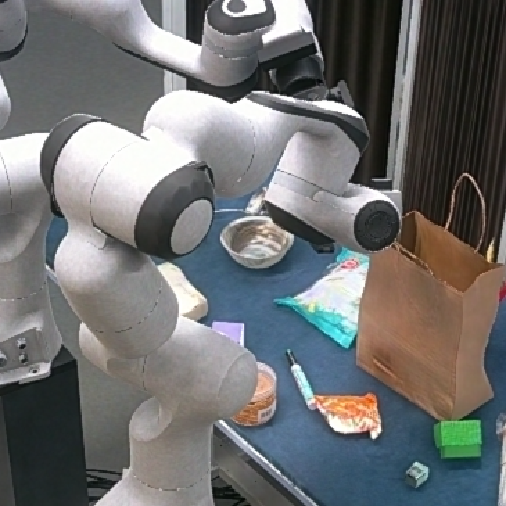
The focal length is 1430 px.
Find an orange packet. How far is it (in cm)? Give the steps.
Position in the image: (340, 409)
Edge pixels: (324, 417), (379, 416)
Apparent size = √((379 − 324)² + (417 − 416)²) = 55 px
Real size ≈ 8.7 cm
Distance = focal length × real size ÷ apparent size = 1430 × 8.7 ÷ 55 = 226.2 cm
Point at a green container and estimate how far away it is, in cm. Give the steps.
Position in the image: (458, 441)
Edge pixels: (435, 441), (482, 438)
Apparent size = √((482 − 435)² + (441 − 438)²) = 47 px
Real size ≈ 7.2 cm
Distance = focal length × real size ÷ apparent size = 1430 × 7.2 ÷ 47 = 219.1 cm
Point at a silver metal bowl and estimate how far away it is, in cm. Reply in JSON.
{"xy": [269, 248], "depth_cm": 264.3}
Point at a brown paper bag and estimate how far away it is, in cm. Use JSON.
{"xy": [429, 294], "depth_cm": 217.5}
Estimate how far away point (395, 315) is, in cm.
225.7
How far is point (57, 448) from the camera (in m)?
2.49
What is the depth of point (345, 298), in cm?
247.3
